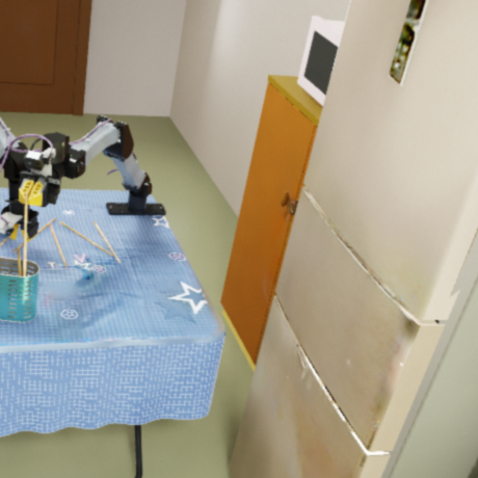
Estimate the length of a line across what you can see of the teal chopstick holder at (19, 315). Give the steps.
Real size ≈ 16.1 cm
Opposite edges: (4, 320), (7, 257)
Size in pixels = √((7 − 4)² + (320 − 257)²) = 63 px
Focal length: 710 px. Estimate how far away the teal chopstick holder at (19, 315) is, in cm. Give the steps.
Depth = focal length × real size / size in pixels = 710 × 16.1 / 63 = 181.4 cm
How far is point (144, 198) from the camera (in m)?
2.400
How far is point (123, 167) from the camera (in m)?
2.202
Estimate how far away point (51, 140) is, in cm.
177.8
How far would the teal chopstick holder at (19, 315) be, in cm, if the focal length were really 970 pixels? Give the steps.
Depth = focal length × real size / size in pixels = 970 × 16.1 / 63 = 247.9 cm
